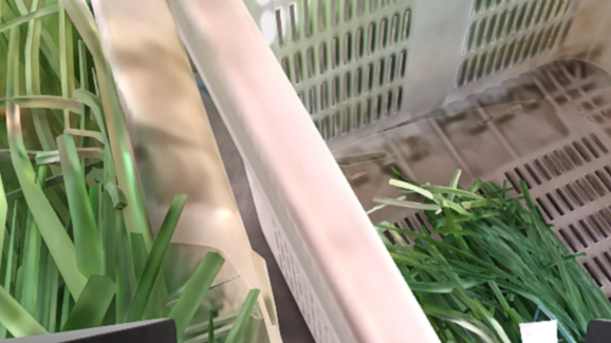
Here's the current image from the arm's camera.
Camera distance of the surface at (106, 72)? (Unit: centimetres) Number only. 23
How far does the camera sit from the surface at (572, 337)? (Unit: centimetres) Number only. 48
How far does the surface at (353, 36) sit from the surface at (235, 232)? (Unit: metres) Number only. 0.35
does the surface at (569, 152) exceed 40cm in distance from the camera yes
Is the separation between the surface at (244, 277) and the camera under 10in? yes
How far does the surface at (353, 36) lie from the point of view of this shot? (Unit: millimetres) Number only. 521
